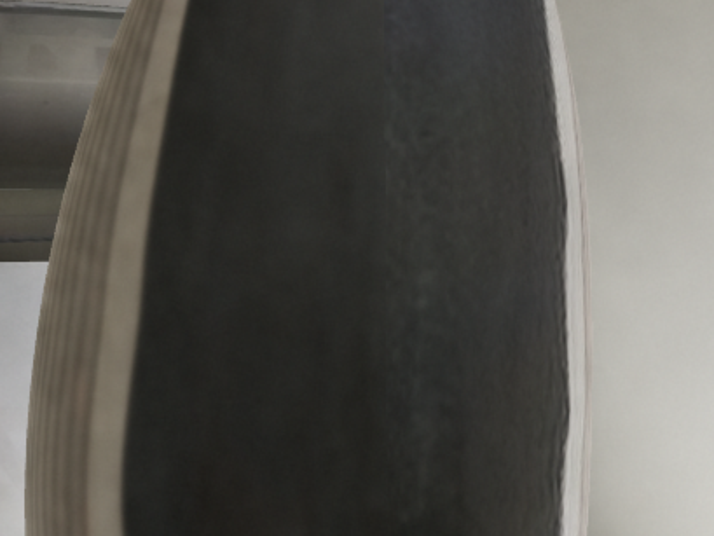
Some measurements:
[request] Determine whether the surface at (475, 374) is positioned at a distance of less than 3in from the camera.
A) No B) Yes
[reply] A
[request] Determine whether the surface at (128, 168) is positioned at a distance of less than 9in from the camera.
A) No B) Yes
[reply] B
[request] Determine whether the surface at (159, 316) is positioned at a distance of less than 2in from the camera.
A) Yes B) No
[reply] B
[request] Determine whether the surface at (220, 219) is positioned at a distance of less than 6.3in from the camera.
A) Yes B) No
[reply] A
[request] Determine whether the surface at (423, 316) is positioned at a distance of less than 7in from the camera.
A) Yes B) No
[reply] A
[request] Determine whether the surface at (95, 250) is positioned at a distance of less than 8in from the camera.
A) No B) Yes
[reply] B
